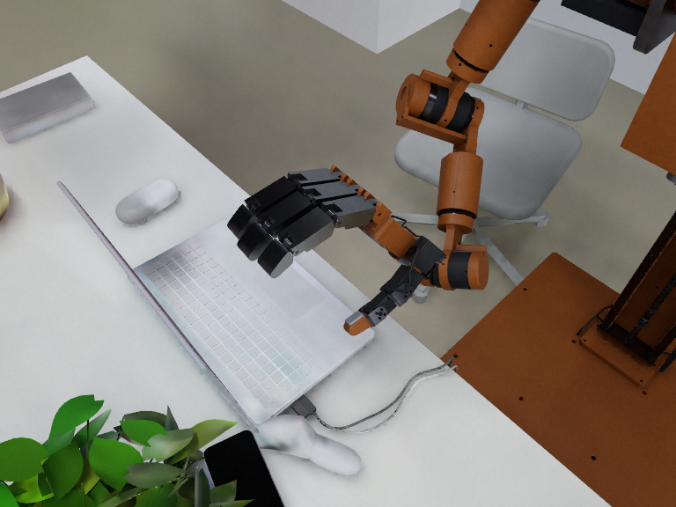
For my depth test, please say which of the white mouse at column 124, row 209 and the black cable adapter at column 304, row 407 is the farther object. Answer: the white mouse
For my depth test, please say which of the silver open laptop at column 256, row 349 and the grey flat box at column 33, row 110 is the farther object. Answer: the grey flat box
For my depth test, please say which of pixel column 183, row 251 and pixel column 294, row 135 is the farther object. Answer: pixel column 294, row 135
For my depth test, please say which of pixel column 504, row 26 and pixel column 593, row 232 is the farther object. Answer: pixel column 593, row 232
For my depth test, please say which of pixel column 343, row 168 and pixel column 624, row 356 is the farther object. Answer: pixel column 343, row 168
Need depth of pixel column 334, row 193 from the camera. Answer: 71.0 cm
